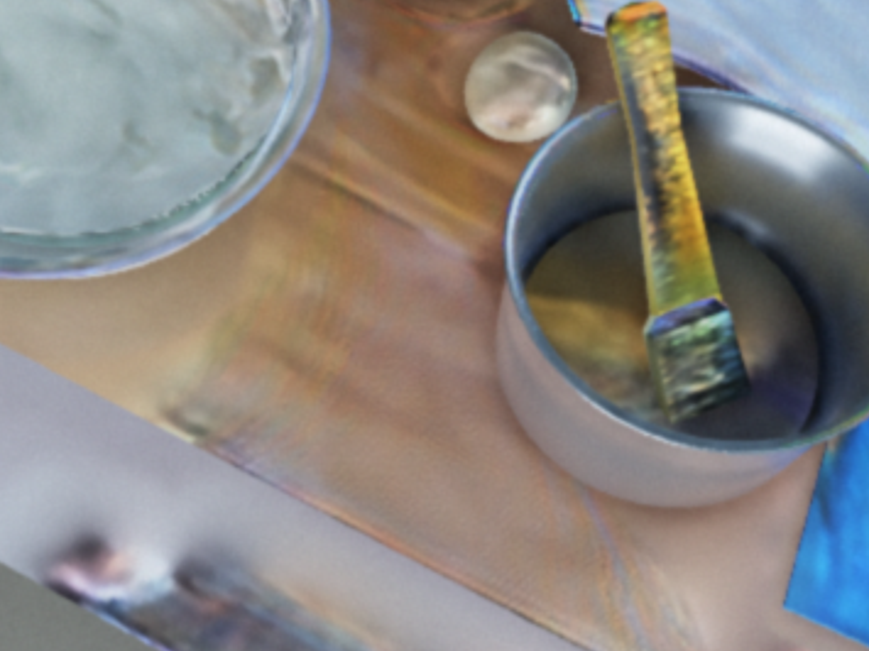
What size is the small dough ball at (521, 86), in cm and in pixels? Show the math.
Real size: about 4.7 cm
Edges: (465, 86), (577, 86)
Size in pixels = 577 - 465 = 112 px
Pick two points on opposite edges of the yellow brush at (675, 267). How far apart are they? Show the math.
Real size: about 14.7 cm
Edges: (617, 10), (708, 410)
Size in pixels = sqrt((708 - 617)^2 + (410 - 10)^2) = 410 px
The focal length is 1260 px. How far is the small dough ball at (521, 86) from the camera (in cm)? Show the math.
Distance from the camera = focal length * real size / size in pixels = 1260 * 4.7 / 112 = 52.9 cm
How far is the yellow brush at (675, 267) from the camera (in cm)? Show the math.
Distance from the camera = focal length * real size / size in pixels = 1260 * 14.7 / 410 = 45.2 cm
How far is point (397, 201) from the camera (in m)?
0.513
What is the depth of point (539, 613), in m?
0.435
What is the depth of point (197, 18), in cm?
52.0
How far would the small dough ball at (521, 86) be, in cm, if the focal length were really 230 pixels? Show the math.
Distance from the camera = focal length * real size / size in pixels = 230 * 4.7 / 112 = 9.7 cm
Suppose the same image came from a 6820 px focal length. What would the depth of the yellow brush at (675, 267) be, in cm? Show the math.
Distance from the camera = focal length * real size / size in pixels = 6820 * 14.7 / 410 = 244.5 cm
